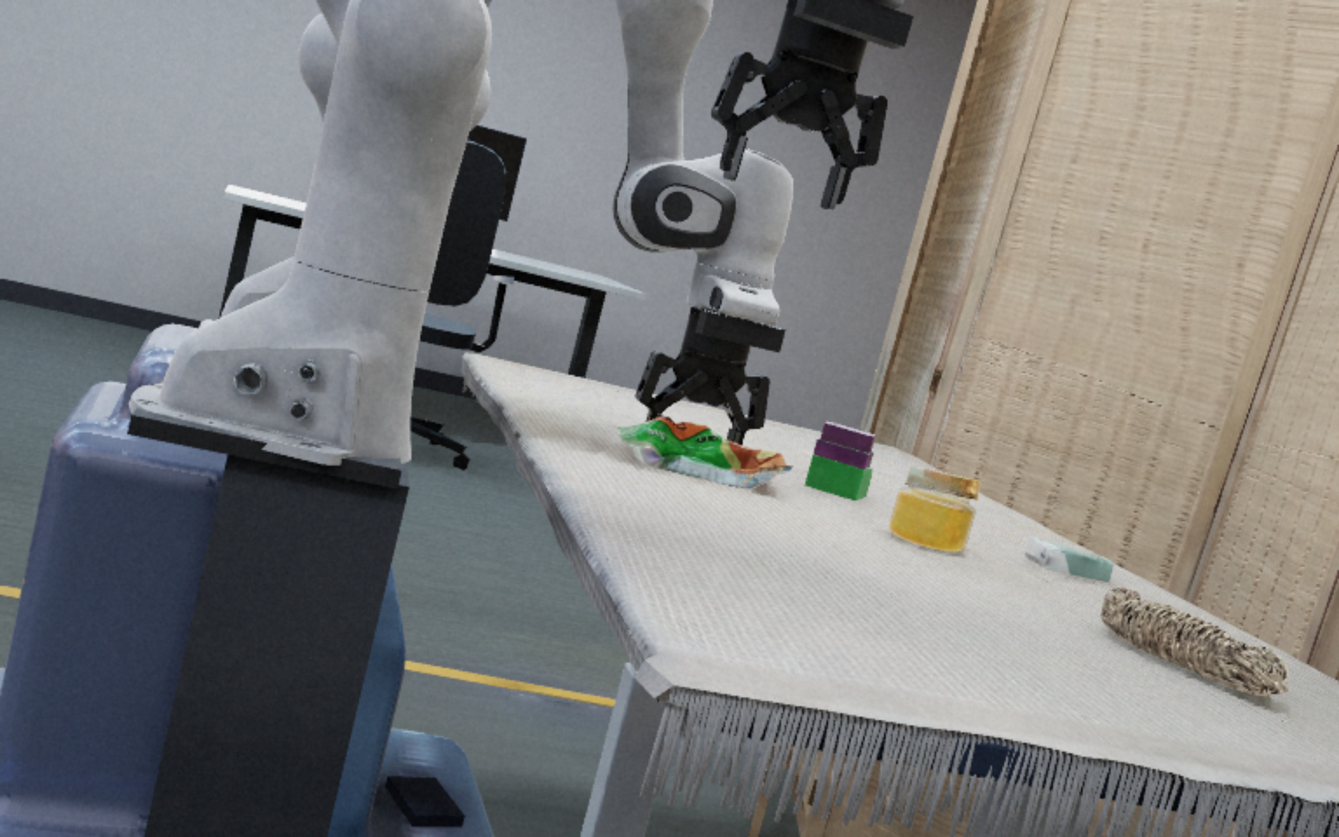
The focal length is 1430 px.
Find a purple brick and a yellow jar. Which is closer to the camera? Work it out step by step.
Purple brick: at (830, 449), depth ≈ 165.1 cm
Yellow jar: at (942, 529), depth ≈ 144.7 cm
Depths: 144.7 < 165.1
Closer to the camera: yellow jar
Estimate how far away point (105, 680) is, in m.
1.287
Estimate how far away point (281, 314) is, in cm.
111.3
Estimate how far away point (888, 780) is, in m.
0.841
